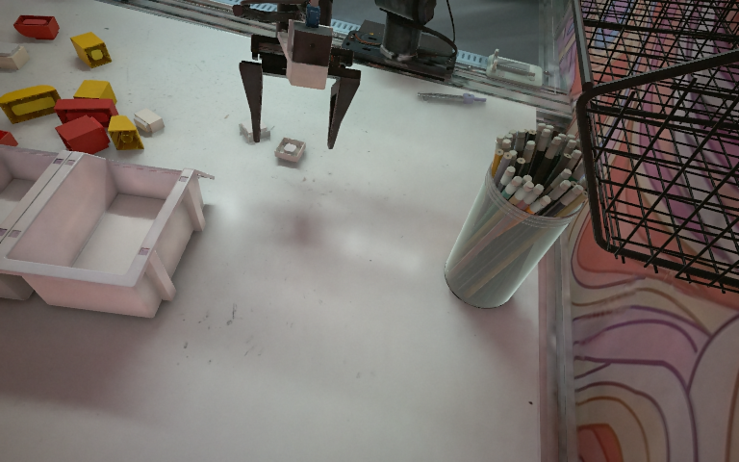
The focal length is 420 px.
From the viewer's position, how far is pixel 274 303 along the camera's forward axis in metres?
0.43

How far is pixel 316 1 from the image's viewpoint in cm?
33.4

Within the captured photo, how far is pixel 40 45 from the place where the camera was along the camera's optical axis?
64.9 centimetres

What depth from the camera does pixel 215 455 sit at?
339 millimetres

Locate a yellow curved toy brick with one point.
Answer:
(14,108)

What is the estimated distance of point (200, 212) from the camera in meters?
0.46

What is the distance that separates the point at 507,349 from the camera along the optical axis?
425 mm

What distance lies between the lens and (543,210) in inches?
13.47

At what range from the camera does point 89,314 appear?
0.40 m

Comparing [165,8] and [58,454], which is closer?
[58,454]

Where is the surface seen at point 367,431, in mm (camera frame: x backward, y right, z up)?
(-363, -2, -175)

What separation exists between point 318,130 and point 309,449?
415 millimetres

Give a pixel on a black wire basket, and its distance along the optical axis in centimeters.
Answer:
(726,61), 11.1 centimeters

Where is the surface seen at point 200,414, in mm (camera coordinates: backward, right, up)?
(-356, -145, -157)

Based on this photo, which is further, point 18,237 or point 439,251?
point 439,251

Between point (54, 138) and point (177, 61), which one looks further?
point (177, 61)

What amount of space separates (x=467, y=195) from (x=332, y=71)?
0.24 m

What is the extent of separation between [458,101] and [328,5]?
1.069ft

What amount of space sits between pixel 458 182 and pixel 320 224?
202 mm
